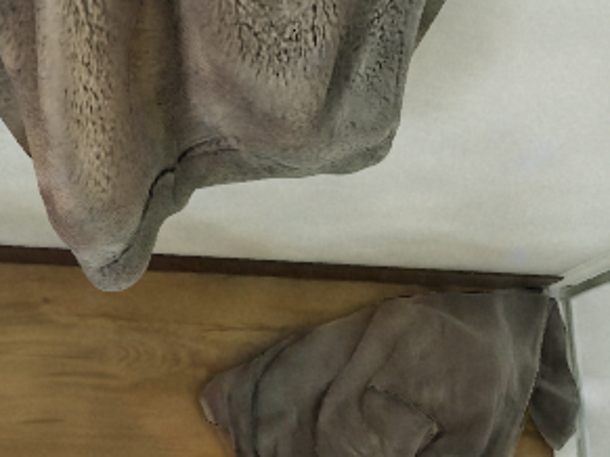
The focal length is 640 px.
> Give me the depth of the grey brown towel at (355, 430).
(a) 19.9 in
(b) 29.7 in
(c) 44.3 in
(c)
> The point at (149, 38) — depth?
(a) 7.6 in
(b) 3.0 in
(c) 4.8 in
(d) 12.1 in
(d)
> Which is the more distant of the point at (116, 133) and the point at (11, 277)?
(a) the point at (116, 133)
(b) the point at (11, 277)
(b)
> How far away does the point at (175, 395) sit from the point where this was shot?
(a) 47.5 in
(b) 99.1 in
(a)
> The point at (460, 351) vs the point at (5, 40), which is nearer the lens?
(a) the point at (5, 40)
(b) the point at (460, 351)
(a)
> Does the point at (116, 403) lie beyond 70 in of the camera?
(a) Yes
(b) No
(b)
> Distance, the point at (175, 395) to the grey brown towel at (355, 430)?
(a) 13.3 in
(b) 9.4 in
(a)
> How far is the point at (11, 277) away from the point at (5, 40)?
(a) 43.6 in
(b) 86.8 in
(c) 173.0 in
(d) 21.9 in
(a)
